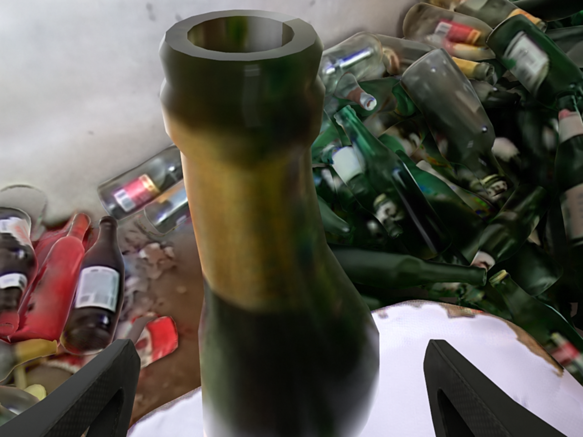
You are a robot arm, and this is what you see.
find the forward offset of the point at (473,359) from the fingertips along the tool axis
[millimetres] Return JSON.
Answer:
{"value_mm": 120}
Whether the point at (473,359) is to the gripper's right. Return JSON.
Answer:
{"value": true}
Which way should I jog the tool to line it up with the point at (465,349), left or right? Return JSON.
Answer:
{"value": "right"}
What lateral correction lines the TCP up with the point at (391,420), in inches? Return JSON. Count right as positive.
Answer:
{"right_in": 2.7}
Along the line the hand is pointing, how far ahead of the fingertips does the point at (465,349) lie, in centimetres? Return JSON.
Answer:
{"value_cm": 12.8}
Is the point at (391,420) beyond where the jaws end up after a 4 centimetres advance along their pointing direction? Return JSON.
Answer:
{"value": true}
